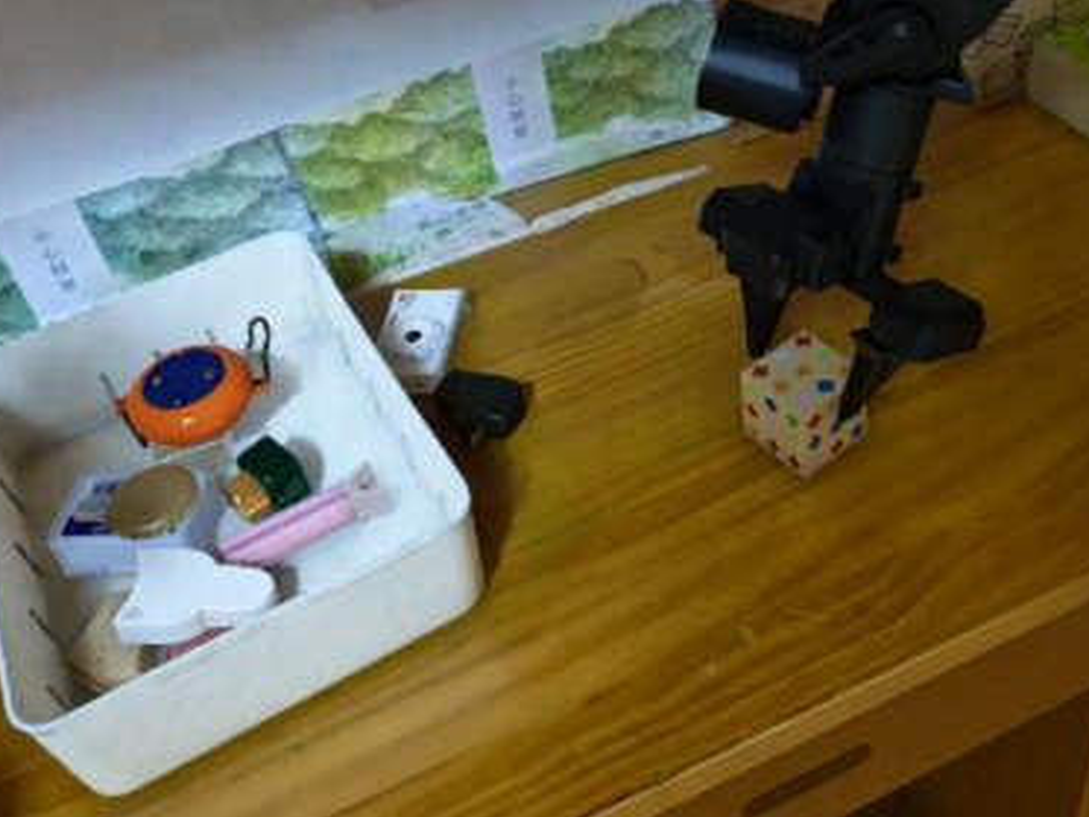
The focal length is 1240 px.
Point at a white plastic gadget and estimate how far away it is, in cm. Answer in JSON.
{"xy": [171, 616], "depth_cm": 70.4}
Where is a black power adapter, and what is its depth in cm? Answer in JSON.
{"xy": [484, 411], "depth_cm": 82.6}
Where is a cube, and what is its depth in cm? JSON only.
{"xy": [786, 417], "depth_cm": 76.4}
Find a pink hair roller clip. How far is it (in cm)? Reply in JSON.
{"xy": [262, 551], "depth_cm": 76.0}
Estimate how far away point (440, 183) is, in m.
1.064
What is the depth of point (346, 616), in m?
0.672
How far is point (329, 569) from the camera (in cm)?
76.9
